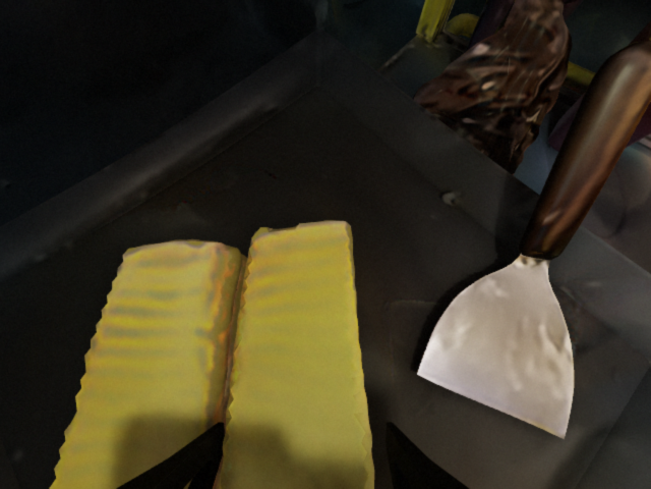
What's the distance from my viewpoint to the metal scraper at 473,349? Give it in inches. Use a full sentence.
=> The metal scraper at 473,349 lies at roughly 6.0in from the camera.
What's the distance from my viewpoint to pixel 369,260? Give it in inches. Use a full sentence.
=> Pixel 369,260 lies at roughly 7.4in from the camera.
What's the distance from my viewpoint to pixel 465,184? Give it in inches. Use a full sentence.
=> Pixel 465,184 lies at roughly 7.8in from the camera.
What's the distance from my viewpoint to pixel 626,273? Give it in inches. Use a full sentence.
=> Pixel 626,273 lies at roughly 6.3in from the camera.
